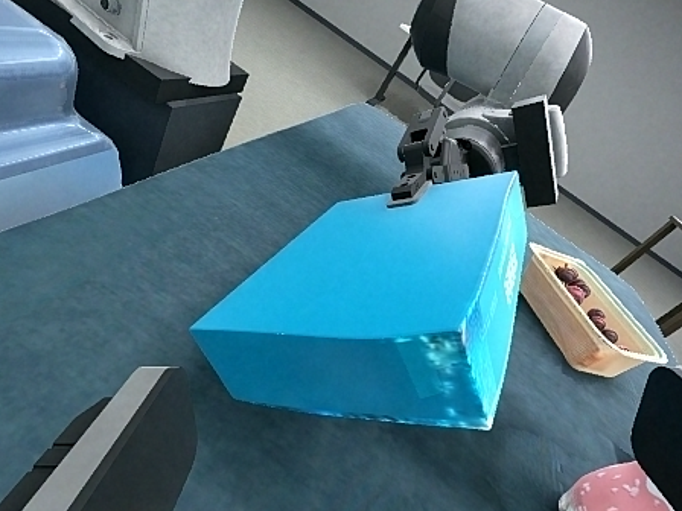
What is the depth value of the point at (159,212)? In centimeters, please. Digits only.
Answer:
32.0
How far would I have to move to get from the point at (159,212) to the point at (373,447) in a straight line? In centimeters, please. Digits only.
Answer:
22.8
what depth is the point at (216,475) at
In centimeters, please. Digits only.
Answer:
20.1
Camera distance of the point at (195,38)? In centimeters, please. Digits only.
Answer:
45.1
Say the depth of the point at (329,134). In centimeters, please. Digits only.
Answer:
63.5
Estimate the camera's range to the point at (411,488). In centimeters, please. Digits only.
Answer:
24.9
